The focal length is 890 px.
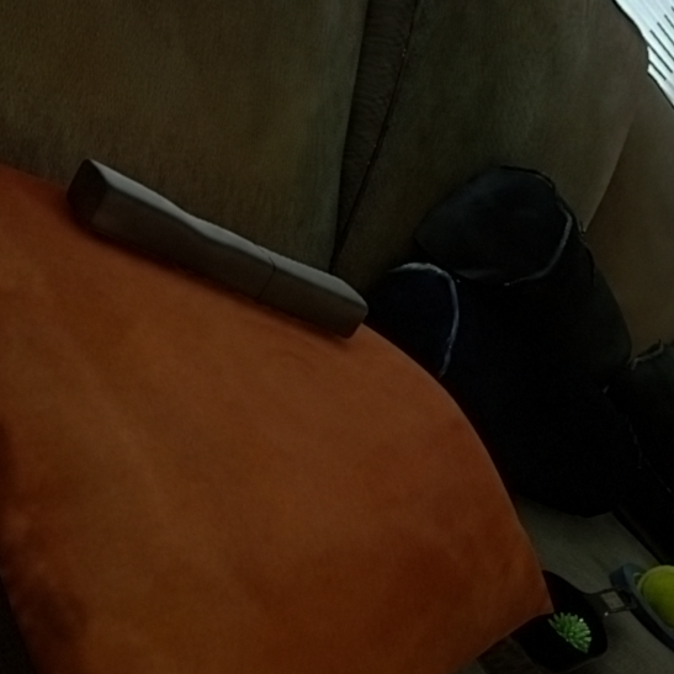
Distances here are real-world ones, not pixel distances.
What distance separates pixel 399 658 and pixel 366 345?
210 mm

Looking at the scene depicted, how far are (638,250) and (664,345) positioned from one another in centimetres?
20.0

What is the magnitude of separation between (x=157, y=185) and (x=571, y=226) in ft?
1.36

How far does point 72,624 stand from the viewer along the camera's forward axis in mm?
336

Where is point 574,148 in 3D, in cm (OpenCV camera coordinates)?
(28.6, -22.7, 109.4)

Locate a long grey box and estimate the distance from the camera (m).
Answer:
[302,301], 0.537 m

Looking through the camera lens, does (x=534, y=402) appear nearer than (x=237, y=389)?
No

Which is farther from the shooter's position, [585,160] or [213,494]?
[585,160]

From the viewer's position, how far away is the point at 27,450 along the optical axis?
36.3 centimetres

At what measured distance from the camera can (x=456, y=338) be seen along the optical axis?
2.656 feet

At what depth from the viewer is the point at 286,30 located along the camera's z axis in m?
0.74

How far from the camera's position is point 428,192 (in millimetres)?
895

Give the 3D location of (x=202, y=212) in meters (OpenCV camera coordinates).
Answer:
(-0.104, -0.096, 0.692)

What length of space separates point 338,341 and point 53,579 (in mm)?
265

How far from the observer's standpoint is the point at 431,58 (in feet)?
2.76

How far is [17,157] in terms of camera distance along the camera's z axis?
557 mm

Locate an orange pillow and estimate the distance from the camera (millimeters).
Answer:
[260,600], 381 millimeters

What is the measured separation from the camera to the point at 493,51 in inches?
35.24

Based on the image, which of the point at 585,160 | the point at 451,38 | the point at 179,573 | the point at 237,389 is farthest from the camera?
the point at 585,160
